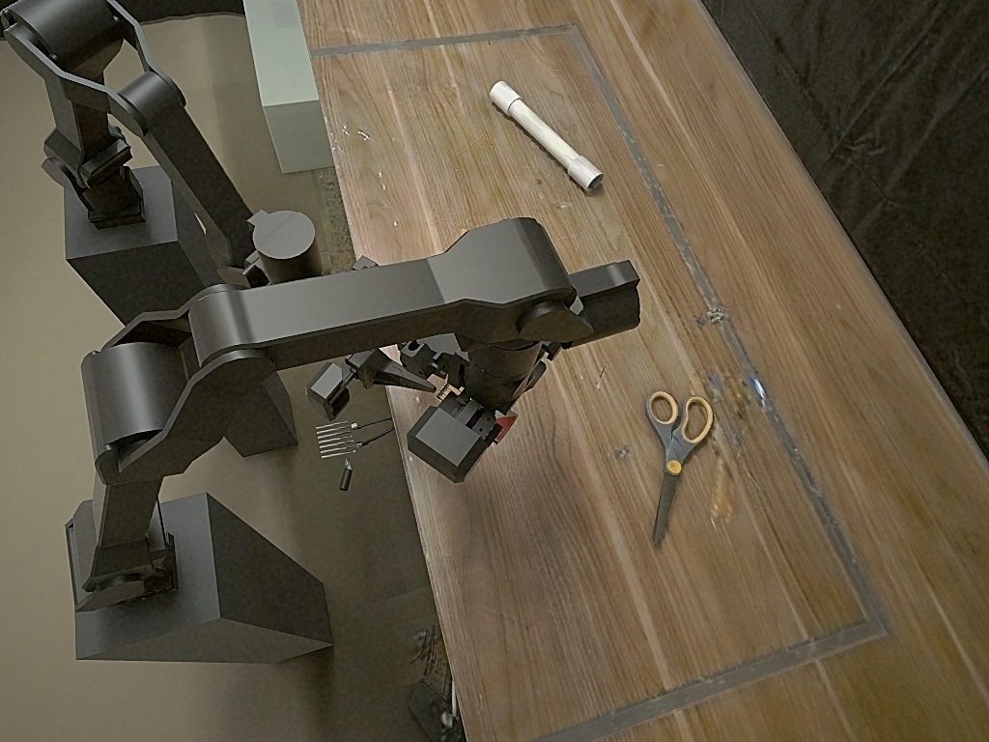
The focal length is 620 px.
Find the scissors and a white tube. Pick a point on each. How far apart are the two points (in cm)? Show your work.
Scissors: pixel (677, 441), depth ≈ 77.8 cm
White tube: pixel (575, 168), depth ≈ 93.8 cm
Offset across the image ≈ 40.5 cm
Depth offset = 93.8 − 77.8 = 16.0 cm
Distance = √(offset across the image² + depth offset²) = √(40.5² + 16.0²) = 43.5 cm
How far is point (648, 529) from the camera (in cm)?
74.0
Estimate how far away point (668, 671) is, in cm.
67.6
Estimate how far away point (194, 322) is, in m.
0.341
